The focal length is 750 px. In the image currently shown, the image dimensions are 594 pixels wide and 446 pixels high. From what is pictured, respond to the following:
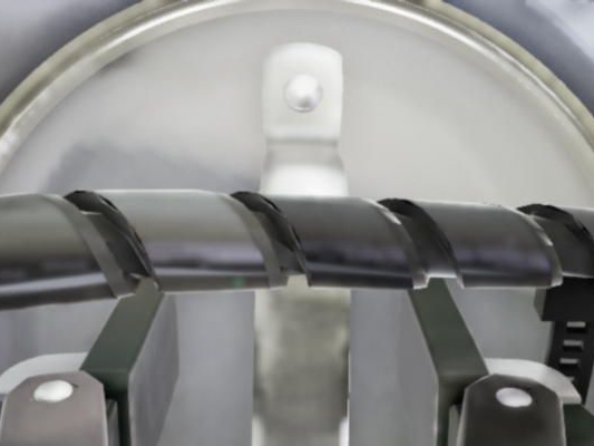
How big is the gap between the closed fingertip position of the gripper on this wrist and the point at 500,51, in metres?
0.082

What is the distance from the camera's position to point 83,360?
10.7 cm

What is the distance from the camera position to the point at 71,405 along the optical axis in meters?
0.088

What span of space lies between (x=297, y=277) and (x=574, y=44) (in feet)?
0.318

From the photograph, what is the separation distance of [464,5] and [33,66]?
4.11 inches

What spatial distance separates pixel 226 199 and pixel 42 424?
33 mm

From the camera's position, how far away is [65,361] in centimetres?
10.7

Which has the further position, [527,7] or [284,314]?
[527,7]

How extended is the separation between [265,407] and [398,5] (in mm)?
101

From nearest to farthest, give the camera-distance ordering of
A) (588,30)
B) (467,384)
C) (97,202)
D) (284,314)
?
(97,202), (467,384), (284,314), (588,30)

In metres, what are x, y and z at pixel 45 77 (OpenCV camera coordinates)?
(-0.056, -0.033, 0.169)

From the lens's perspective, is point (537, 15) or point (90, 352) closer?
point (90, 352)

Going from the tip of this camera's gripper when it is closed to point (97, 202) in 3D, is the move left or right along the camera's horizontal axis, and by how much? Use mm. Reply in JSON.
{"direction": "left", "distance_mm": 18}

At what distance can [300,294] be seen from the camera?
122mm

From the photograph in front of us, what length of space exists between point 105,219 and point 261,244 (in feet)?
0.052

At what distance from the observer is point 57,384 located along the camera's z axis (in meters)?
0.091

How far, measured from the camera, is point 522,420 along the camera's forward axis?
8.5 centimetres

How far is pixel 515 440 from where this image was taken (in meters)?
0.082

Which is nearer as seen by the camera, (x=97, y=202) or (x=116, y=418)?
(x=97, y=202)

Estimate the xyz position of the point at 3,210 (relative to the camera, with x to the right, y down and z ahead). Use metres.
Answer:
(-0.026, -0.001, 0.067)

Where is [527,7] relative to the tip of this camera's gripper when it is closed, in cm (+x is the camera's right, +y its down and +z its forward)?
(5.5, -6.9, 3.7)

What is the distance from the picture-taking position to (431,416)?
0.346 ft

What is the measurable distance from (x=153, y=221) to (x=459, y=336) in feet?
0.183

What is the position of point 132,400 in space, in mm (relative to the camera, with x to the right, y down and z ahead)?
(-22, 24, 102)

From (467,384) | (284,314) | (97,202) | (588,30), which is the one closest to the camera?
(97,202)

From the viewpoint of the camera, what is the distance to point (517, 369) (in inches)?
4.15

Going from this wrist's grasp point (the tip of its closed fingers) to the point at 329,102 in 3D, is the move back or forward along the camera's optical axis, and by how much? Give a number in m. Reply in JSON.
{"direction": "forward", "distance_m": 0.022}
